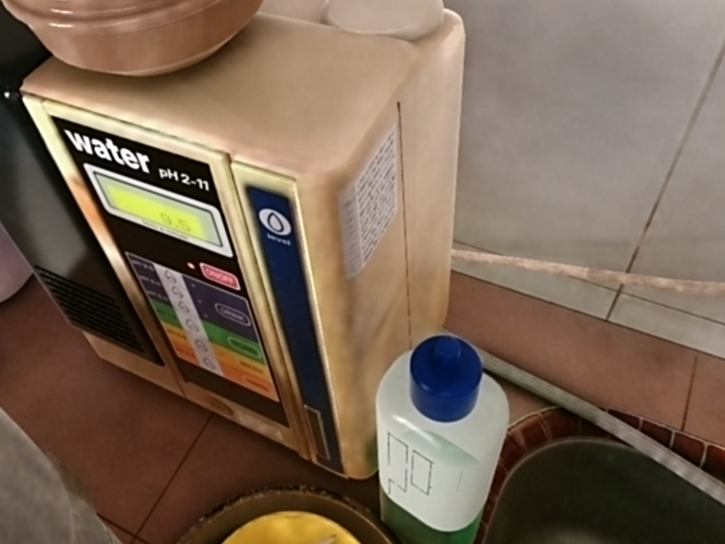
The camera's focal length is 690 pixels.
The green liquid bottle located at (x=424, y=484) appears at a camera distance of 0.328 metres.
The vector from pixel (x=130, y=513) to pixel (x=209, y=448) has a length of 0.066 metres.
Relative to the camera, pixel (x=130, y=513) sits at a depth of 0.455 metres.
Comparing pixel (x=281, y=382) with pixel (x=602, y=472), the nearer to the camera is pixel (x=281, y=382).
